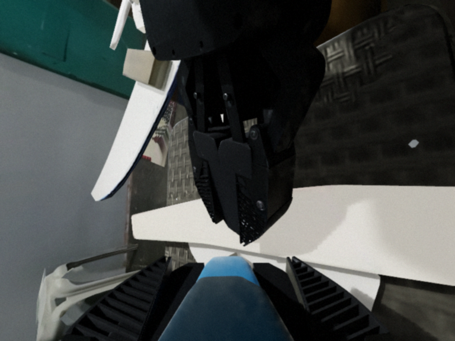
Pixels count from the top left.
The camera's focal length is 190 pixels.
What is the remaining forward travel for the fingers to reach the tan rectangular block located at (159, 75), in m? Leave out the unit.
0.249
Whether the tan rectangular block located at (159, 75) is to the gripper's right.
no
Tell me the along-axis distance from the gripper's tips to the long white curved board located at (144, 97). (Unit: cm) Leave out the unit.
32.6
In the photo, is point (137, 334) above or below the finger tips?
below
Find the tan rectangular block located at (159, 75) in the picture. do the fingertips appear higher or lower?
lower
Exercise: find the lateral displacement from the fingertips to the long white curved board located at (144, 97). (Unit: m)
left: 0.178
